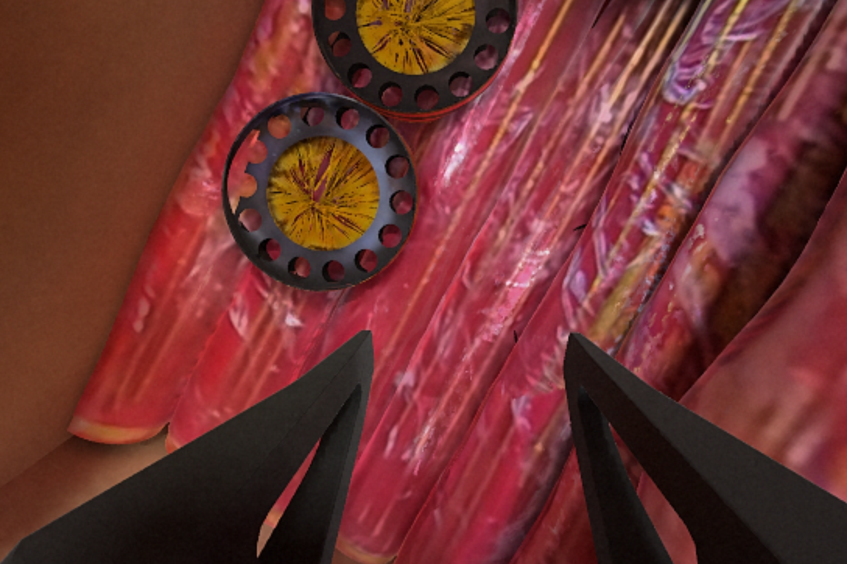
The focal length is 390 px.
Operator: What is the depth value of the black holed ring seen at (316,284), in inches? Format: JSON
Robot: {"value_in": 13.4}
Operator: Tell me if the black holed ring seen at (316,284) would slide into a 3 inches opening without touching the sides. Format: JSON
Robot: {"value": false}
